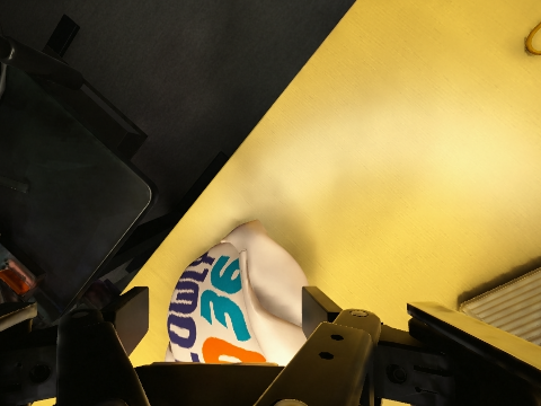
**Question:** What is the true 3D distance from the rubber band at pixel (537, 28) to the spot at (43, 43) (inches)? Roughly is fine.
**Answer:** About 56 in.

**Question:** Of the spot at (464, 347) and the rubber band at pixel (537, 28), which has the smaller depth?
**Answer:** The spot at (464, 347).

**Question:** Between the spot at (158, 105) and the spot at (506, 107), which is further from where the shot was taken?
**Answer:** The spot at (158, 105).

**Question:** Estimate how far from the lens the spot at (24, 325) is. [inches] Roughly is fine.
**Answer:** About 3 in.

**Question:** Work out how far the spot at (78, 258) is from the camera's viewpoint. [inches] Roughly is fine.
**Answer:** About 10 in.

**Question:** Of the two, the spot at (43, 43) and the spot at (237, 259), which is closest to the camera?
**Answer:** The spot at (237, 259).

